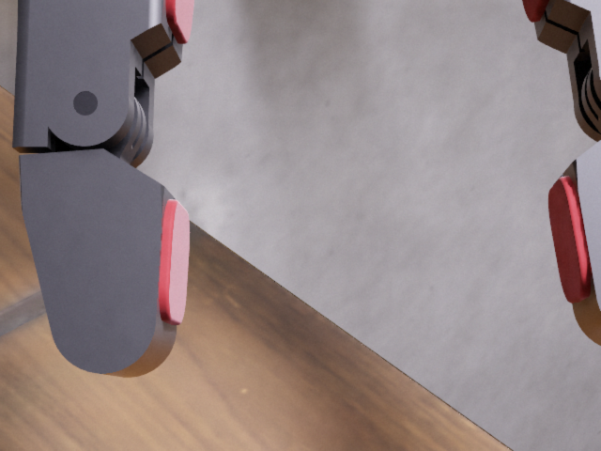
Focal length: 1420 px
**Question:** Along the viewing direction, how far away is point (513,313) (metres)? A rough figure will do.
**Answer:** I'd estimate 1.26 m.

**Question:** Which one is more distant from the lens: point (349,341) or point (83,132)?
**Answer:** Point (349,341), it's more distant.

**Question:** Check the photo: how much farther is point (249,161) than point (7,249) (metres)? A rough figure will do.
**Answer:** It's 0.32 m deeper.

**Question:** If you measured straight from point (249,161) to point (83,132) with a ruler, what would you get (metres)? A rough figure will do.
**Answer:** Close to 0.64 m.

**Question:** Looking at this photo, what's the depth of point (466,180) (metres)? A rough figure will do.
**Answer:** Maybe 1.15 m.

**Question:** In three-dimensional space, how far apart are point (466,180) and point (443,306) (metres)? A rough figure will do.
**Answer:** Just about 0.12 m.

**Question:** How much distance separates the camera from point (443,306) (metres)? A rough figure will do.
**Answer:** About 1.19 m.

